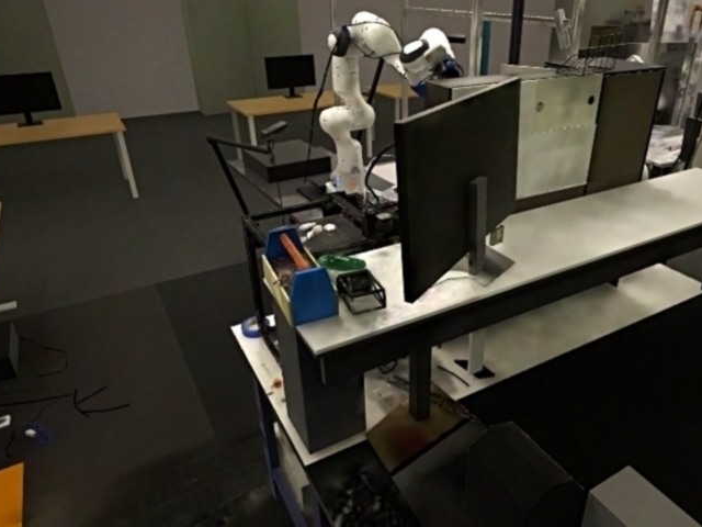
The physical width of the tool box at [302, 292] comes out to 13.3 cm.
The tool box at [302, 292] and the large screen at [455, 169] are 43.2 cm apart.
